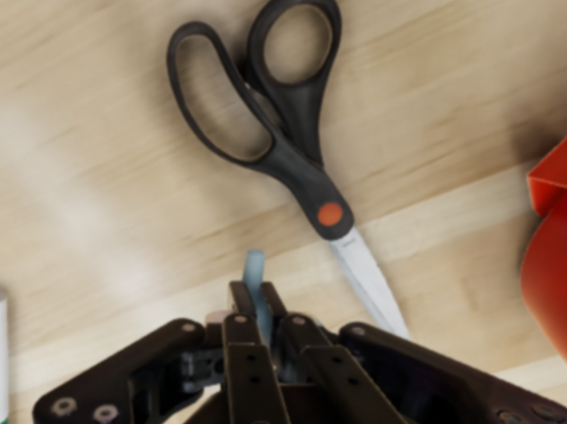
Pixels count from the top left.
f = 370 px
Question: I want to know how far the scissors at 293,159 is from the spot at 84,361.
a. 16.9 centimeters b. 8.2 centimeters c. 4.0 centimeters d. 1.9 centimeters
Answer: a

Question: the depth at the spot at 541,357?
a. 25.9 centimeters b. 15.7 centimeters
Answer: a

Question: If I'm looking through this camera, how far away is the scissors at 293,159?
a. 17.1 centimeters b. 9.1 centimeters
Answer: a

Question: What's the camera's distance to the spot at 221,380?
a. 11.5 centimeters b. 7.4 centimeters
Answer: a

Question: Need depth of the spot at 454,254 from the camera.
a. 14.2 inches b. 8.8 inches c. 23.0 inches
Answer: b

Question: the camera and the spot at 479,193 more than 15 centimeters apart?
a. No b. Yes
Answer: b

